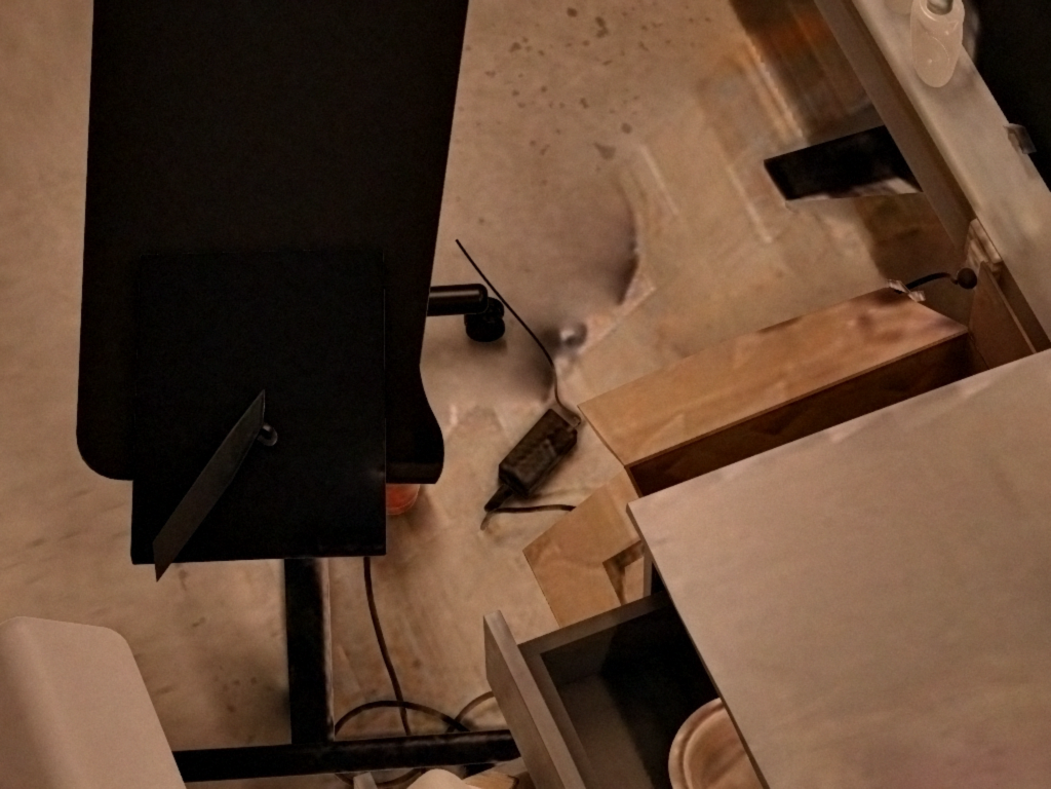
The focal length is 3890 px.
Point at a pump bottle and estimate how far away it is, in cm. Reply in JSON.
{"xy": [929, 19], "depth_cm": 437.2}
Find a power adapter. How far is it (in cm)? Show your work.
Position in the image: (551, 441)
Edges: (509, 452), (543, 481)
Apparent span = √((543 - 509)² + (481 - 452)²) = 45 px
True span ≈ 5.5 cm
Distance = focal length × true span / apparent span = 3890 × 5.5 / 45 = 475.4 cm
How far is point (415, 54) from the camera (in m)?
4.222
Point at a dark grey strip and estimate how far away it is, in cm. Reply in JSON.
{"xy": [223, 472], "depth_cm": 391.3}
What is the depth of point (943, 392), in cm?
375.5
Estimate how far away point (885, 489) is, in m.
3.701
